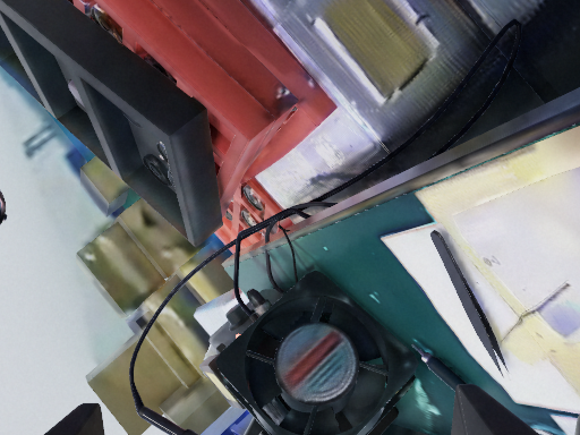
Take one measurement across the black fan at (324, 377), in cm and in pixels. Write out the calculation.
Actual size ≈ 12.3 cm
Edges: (262, 315), (374, 427)
Size in the image = √((374 - 262)² + (427 - 315)²) = 158 px
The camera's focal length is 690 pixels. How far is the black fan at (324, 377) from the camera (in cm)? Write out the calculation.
Distance = focal length × actual size / size in the image = 690 × 12.3 / 158 = 53.7 cm
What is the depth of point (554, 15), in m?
0.688
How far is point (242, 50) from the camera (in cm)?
62.4
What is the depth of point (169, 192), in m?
0.839
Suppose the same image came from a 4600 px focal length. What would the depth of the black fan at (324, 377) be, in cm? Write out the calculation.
Distance = focal length × actual size / size in the image = 4600 × 12.3 / 158 = 358.1 cm
